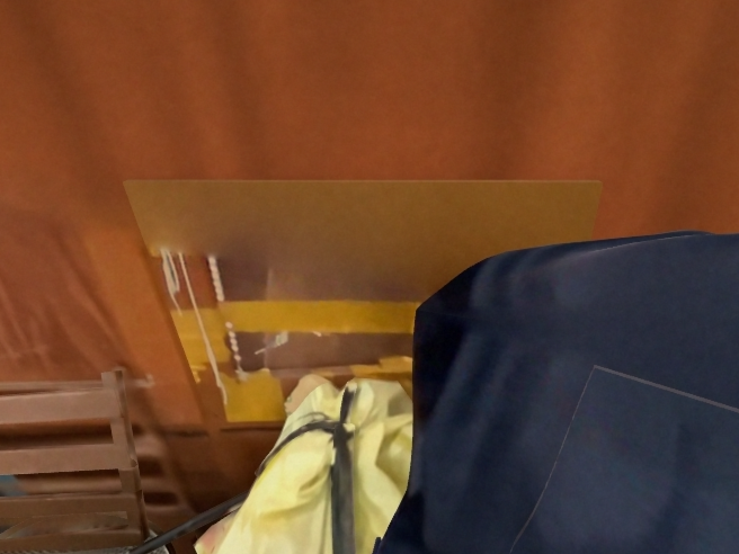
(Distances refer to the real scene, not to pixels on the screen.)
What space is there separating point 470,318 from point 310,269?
0.709 ft

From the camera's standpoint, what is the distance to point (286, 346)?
47.1 centimetres

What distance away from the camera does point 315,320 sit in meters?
0.458

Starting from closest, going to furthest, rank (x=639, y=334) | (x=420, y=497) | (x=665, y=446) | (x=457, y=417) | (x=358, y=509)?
(x=665, y=446) → (x=639, y=334) → (x=457, y=417) → (x=420, y=497) → (x=358, y=509)

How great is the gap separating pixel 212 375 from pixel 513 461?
14.94 inches

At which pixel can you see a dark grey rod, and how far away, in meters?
(239, 499), 0.518 meters

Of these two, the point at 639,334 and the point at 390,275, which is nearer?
the point at 639,334

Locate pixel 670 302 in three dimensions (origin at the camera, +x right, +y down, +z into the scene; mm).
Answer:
(148, 14, 231)

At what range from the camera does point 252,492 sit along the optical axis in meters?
0.448

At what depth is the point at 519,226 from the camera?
0.424 metres

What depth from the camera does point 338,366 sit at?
48.8cm

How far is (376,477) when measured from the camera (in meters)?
0.393

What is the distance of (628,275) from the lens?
0.853 feet

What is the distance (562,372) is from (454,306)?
0.074 m

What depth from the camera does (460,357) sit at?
24.7 cm

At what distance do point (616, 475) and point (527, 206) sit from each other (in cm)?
29.2

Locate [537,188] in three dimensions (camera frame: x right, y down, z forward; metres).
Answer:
(0.149, -0.080, 0.408)

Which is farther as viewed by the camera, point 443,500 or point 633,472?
point 443,500
